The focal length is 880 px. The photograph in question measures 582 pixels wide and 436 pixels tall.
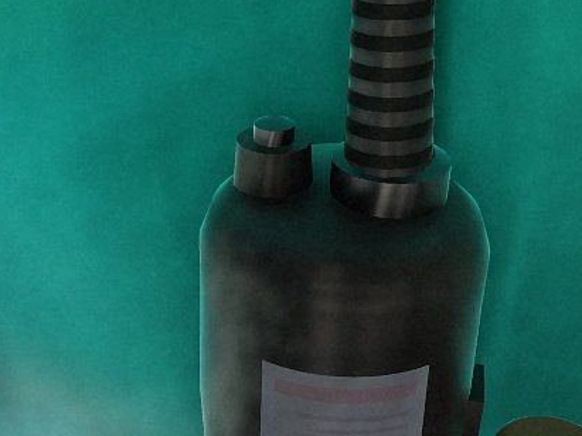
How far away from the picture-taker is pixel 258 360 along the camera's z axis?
0.101m

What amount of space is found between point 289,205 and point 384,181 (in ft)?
0.038

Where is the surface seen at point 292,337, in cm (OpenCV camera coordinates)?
(0.0, 1.3, 9.7)

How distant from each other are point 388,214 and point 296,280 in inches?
0.54

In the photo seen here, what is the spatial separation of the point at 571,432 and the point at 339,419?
0.114 ft

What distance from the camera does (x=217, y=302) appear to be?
103mm

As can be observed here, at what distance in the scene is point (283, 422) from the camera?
102mm

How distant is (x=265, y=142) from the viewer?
10.3 centimetres

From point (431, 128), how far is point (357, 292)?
0.020m

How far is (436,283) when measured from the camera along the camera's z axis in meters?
0.096

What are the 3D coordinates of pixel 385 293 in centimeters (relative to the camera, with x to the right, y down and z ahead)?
(1.0, 0.8, 9.4)

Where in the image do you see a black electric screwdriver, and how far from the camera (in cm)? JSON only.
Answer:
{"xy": [291, 402], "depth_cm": 10.1}

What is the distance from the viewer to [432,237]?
98mm

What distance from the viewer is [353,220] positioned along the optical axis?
0.099 m

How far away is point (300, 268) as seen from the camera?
0.095m
